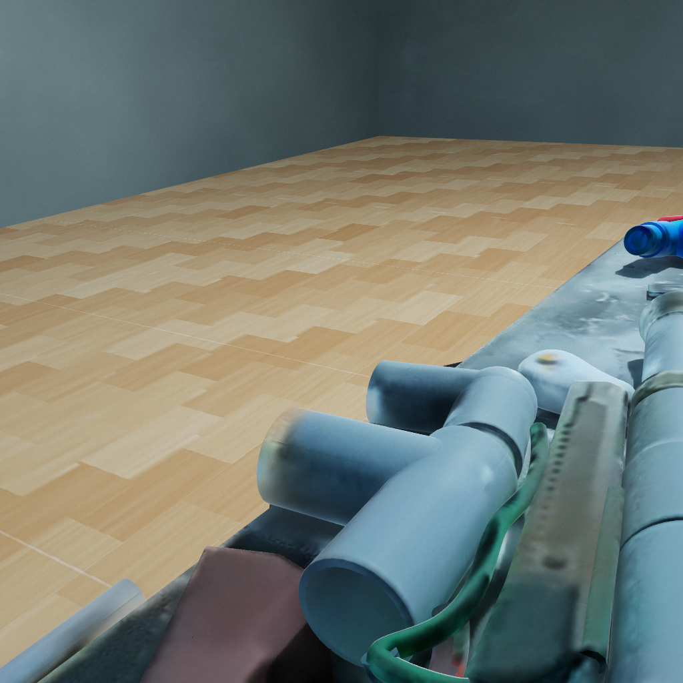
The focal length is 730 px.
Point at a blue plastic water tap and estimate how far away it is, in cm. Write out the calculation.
Pixel: (664, 241)
Endpoints: (653, 221), (653, 257)
Apparent size = 257 - 221 = 36 px
Real size ≈ 2.0 cm
Distance from the camera = focal length × real size / apparent size = 730 × 2.0 / 36 = 40.6 cm
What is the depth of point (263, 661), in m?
0.165
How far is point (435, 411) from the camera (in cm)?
24.6
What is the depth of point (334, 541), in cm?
16.6
